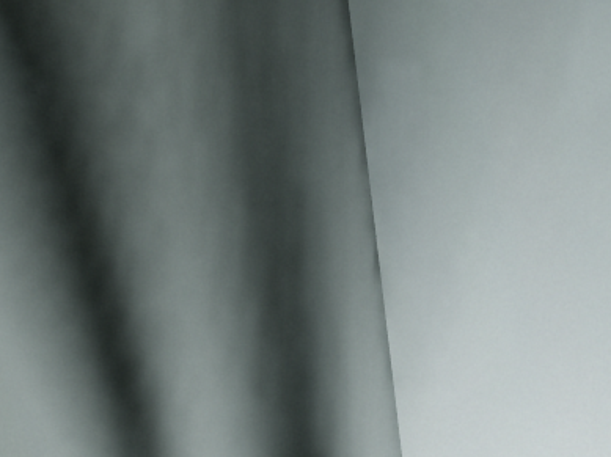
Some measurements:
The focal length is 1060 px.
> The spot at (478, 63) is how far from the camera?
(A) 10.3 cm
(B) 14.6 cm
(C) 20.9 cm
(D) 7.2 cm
(D)
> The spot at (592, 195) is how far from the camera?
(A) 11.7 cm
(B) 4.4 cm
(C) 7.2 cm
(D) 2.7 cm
(C)
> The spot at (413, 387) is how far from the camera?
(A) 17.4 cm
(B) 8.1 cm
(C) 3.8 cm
(B)
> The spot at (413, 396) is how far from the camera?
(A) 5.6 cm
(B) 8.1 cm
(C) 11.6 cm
(B)
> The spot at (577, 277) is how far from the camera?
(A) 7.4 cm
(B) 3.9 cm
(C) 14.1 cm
(A)
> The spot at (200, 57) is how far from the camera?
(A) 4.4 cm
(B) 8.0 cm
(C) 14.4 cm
(B)
